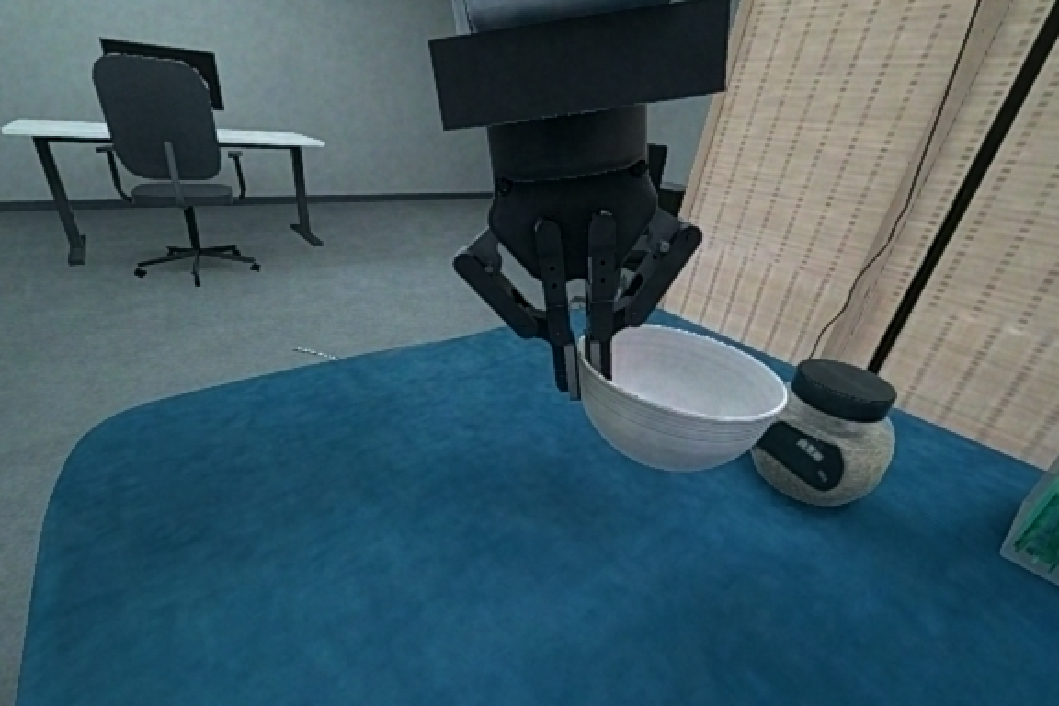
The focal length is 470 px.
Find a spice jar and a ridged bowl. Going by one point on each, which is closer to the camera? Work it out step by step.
Spice jar: at (811, 442), depth ≈ 34.3 cm
Ridged bowl: at (695, 423), depth ≈ 22.6 cm
Depths: 22.6 < 34.3
Closer: ridged bowl
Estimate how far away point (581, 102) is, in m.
0.150
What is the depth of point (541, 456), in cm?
39.4
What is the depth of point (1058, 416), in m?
0.818
